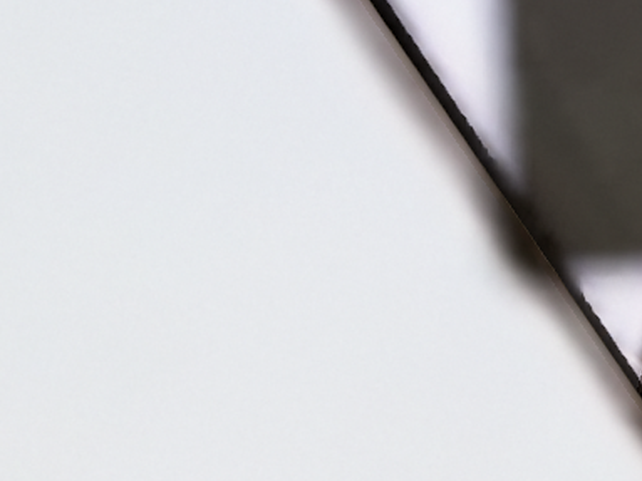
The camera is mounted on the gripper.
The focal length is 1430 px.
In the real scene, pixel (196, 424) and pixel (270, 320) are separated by 10 mm, point to point.
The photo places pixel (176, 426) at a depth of 110 mm.
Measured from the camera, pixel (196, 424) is 110 mm away.
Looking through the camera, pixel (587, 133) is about 111 mm away.
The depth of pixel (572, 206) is 112 mm.
